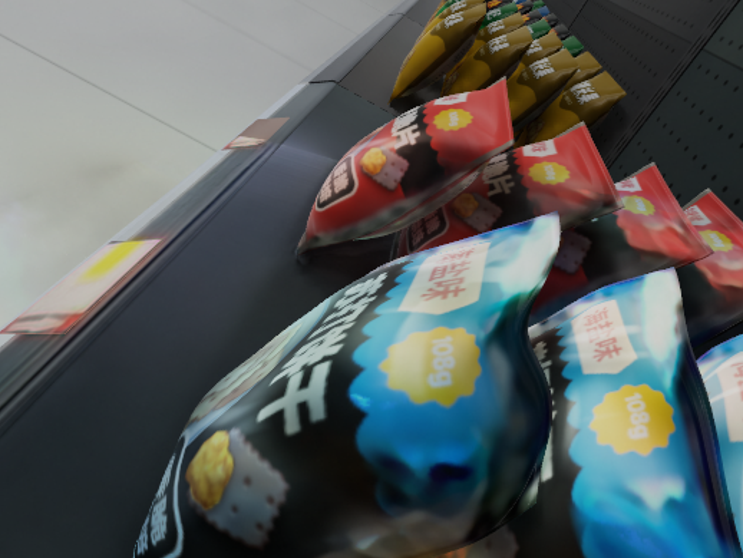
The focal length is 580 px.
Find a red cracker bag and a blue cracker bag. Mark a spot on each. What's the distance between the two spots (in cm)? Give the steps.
Red cracker bag: at (366, 190), depth ≈ 38.1 cm
Blue cracker bag: at (448, 415), depth ≈ 13.9 cm
Gap across the image ≈ 6.2 cm
Depth gap = 38.1 − 13.9 = 24.2 cm
Distance = √(gap across the image² + depth gap²) = √(6.2² + 24.2²) = 25.0 cm
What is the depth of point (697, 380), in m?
0.198
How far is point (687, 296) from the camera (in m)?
0.363
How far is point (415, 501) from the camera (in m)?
0.142
